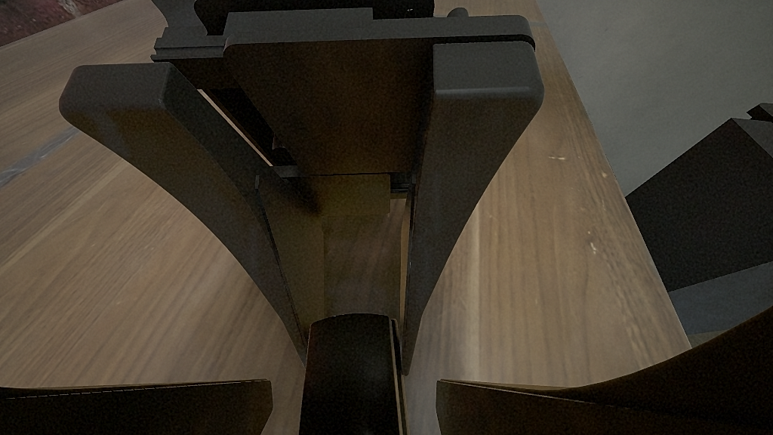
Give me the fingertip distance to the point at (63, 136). around 33.9 centimetres
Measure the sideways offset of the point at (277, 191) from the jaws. 2.6 centimetres to the left
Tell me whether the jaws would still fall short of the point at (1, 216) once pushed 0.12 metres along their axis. no
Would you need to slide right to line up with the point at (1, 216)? no
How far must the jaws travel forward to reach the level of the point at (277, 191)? around 1.0 centimetres
